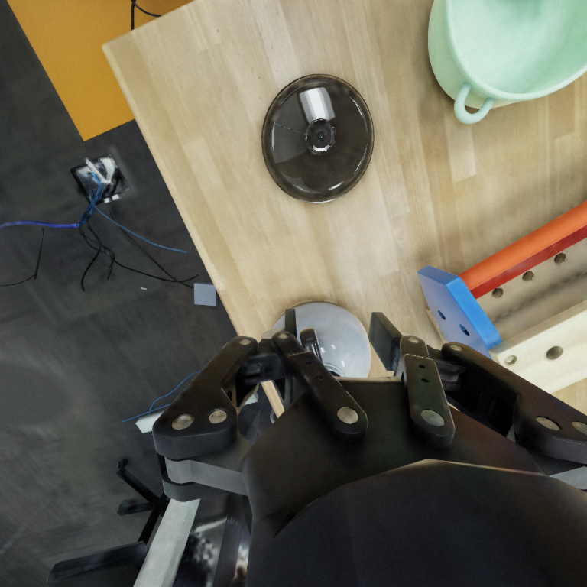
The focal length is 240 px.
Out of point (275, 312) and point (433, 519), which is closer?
point (433, 519)

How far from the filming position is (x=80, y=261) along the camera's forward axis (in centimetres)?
107.5

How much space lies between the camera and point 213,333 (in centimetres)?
118.9

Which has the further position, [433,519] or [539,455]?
[539,455]

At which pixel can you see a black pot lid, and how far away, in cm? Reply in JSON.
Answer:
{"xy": [331, 113], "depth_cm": 24.8}

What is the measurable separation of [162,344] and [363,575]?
4.484 feet

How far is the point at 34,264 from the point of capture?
1.079m

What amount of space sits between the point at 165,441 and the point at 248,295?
26.3cm

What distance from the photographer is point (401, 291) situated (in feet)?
1.070

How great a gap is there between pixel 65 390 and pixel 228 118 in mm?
1690

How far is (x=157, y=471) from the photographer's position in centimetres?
148.1

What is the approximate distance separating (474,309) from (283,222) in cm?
21.9

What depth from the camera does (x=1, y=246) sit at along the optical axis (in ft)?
3.455

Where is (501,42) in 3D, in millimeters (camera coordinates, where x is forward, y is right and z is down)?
(241, 206, -250)

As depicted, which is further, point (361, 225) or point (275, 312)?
point (275, 312)

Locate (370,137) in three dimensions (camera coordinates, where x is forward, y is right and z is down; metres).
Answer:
(0.258, 0.082, -0.166)

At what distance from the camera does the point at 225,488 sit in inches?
2.78

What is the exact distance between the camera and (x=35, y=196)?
990mm
